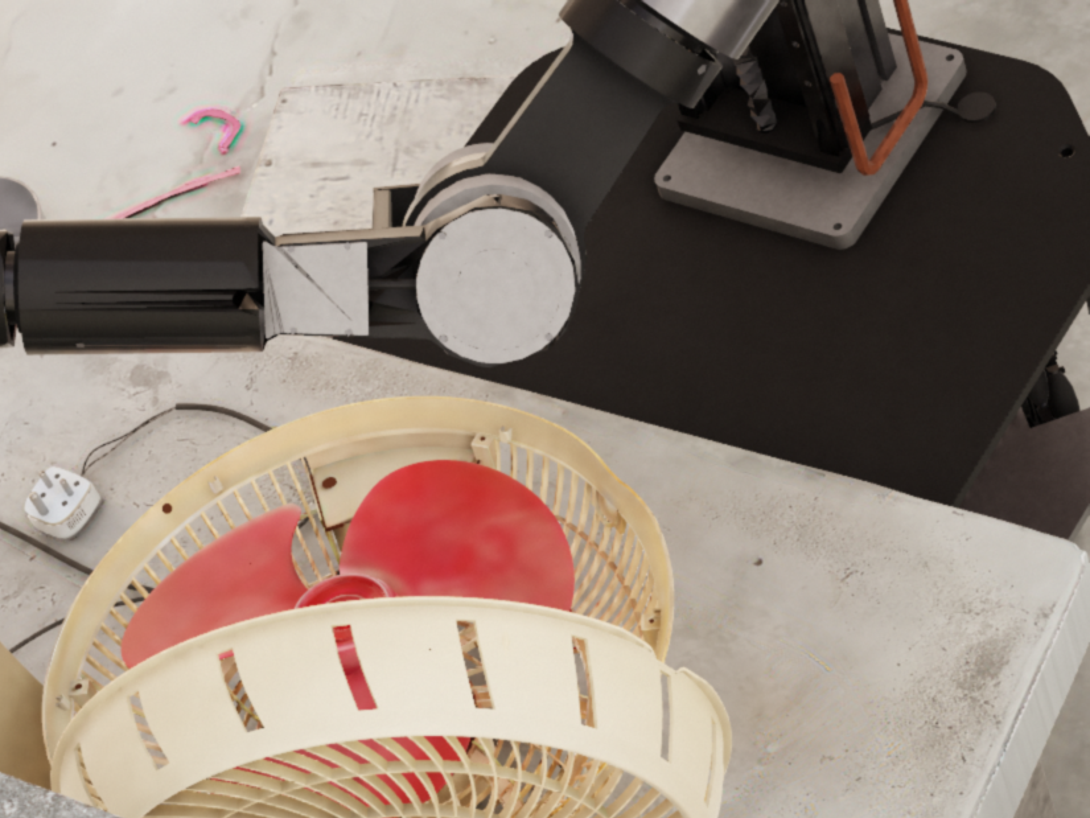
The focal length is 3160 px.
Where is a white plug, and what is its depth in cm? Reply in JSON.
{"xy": [48, 508], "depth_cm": 225.6}
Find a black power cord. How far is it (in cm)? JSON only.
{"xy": [16, 534], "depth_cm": 226.8}
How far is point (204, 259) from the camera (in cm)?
143.2
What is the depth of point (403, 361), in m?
2.27
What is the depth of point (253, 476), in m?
2.08
